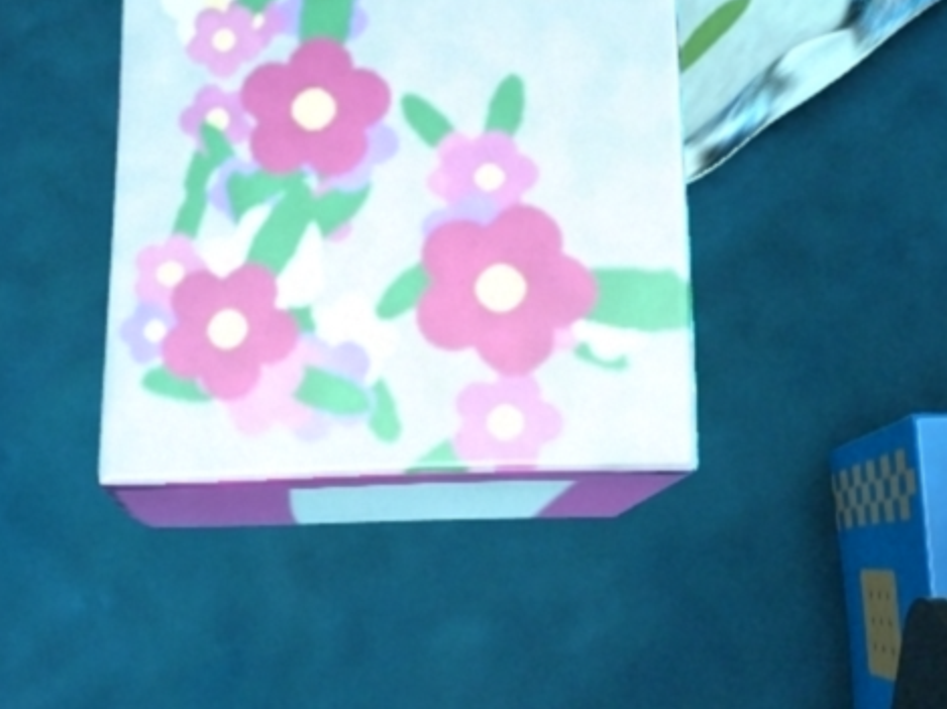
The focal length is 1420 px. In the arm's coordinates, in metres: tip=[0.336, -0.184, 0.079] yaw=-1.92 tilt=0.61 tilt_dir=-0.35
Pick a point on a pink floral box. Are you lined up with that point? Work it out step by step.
Pink floral box: pixel (477, 275)
Spot straight below the gripper: (393, 659)
Gap right in the picture ≈ 0.009 m
Gap up in the picture ≈ 0.036 m
Picture right, in the arm's axes = (cos(yaw), sin(yaw)) = (cos(-1.92), sin(-1.92)) = (-0.342, -0.940)
Picture up, in the arm's axes = (-sin(yaw), cos(yaw)) = (0.940, -0.342)
Move = gap right · picture right + gap up · picture up = 0.009 · (-0.342, -0.940) + 0.036 · (0.940, -0.342) = (0.031, -0.021) m
Goal = tip + move = (0.336, -0.184) + (0.031, -0.021) = (0.367, -0.205) m
Length of the move = √(0.031² + (-0.021)²) = 0.037 m
Lined up (within 0.02 m)? 0.037 ≥ 0.02, so no
